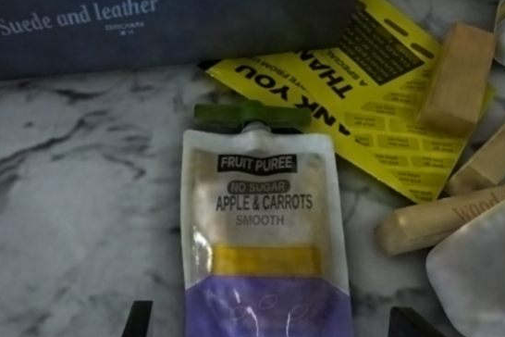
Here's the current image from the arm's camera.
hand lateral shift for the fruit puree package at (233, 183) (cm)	0.9 to the left
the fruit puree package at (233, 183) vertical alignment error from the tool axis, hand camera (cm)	4.6 up
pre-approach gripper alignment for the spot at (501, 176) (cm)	11.7 to the right / 4.8 up
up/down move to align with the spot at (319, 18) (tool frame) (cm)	13.1 up
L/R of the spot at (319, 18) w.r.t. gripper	right
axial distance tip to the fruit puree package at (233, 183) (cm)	3.5
